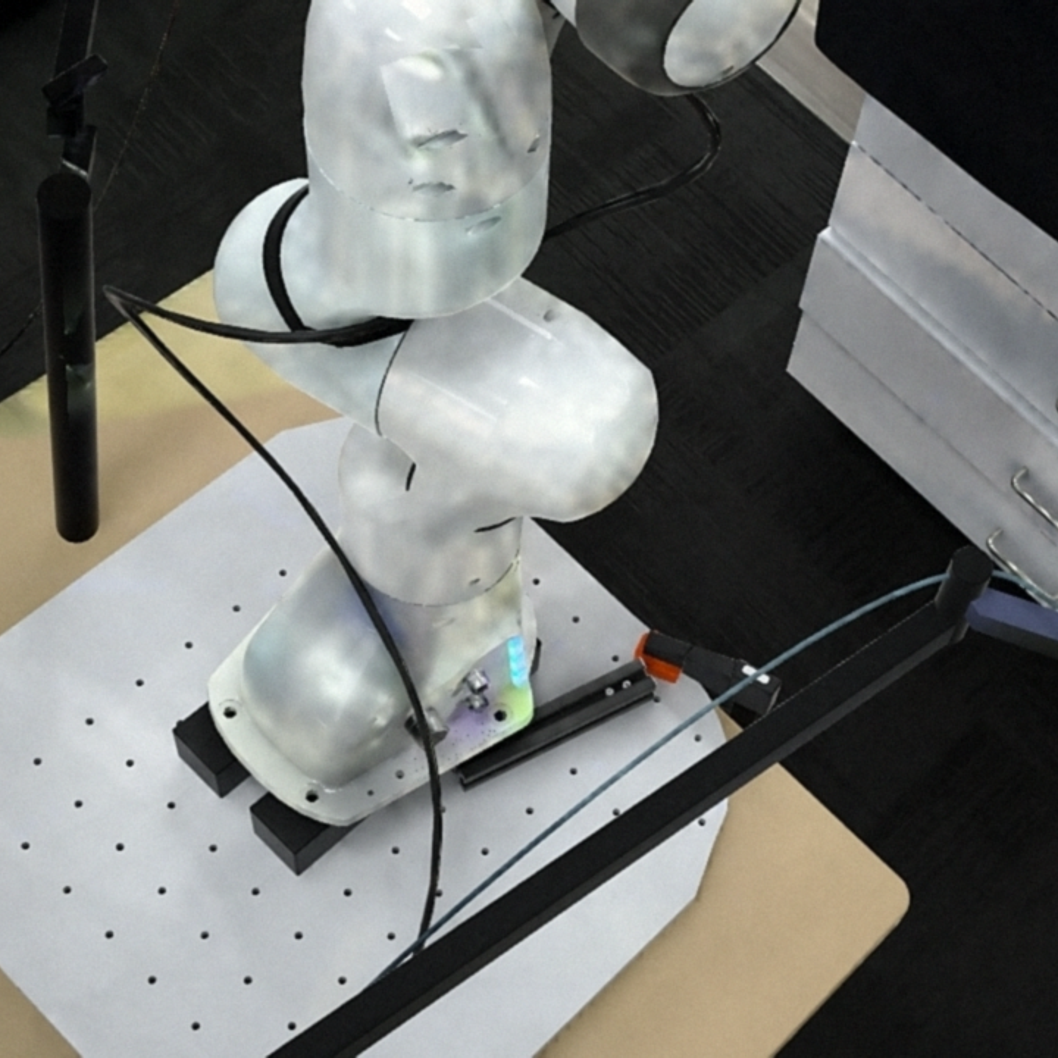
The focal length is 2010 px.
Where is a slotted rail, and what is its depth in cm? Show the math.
Location: (609, 698)
Edges: (455, 772), (649, 676)
Apparent size = √((649 - 455)² + (772 - 676)²) = 216 px
Actual size ≈ 15.1 cm
Distance = focal length · actual size / apparent size = 2010 · 15.1 / 216 = 140.5 cm
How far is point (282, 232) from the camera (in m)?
1.018
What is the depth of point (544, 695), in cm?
142.2
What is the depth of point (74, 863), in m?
1.311
